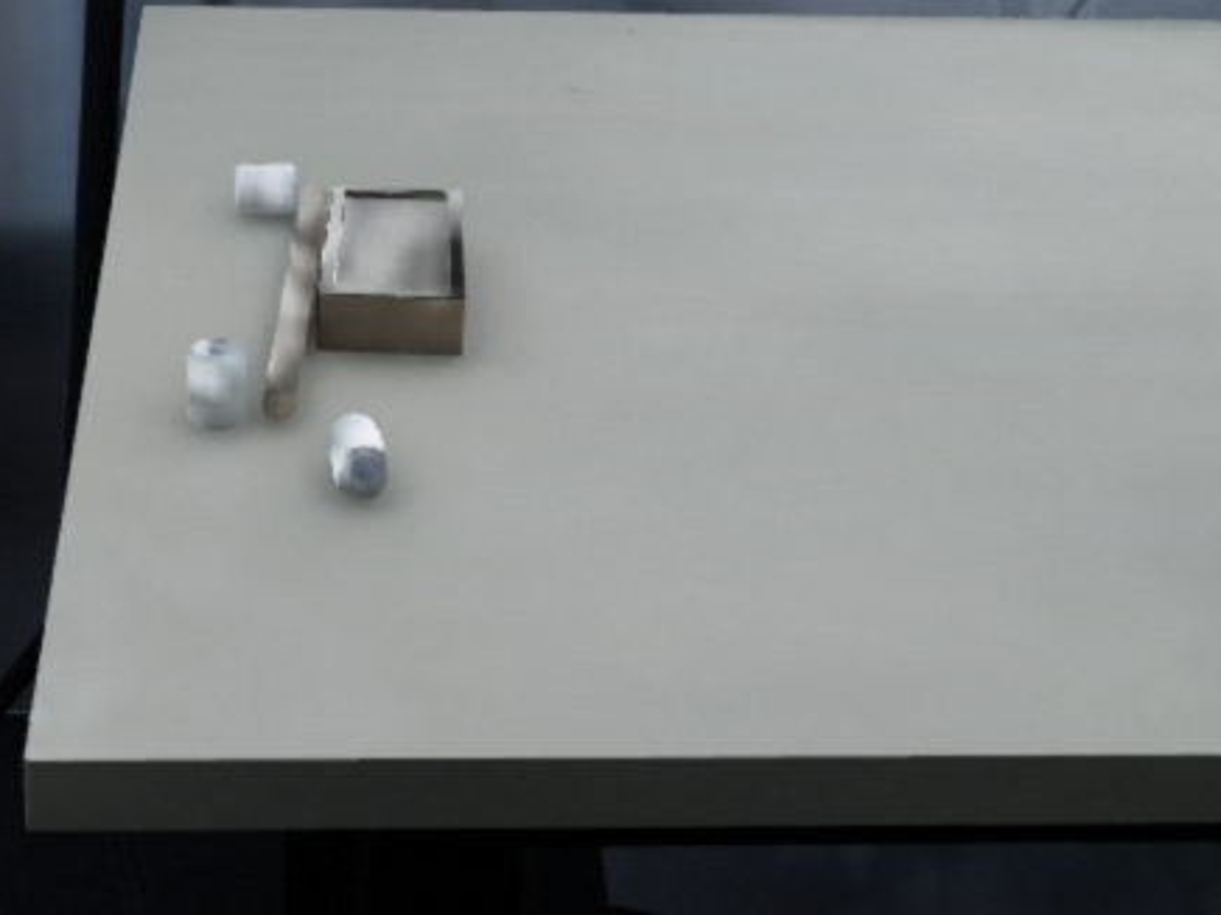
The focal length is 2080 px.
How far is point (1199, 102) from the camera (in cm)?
96.2
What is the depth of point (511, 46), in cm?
103.3
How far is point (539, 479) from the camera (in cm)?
57.1
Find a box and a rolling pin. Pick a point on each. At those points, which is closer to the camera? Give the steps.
Box: at (418, 284), depth ~ 66.2 cm
Rolling pin: at (275, 401), depth ~ 60.0 cm
Depths: 60.0 < 66.2
Closer to the camera: rolling pin
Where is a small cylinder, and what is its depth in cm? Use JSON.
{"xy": [362, 437], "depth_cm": 55.2}
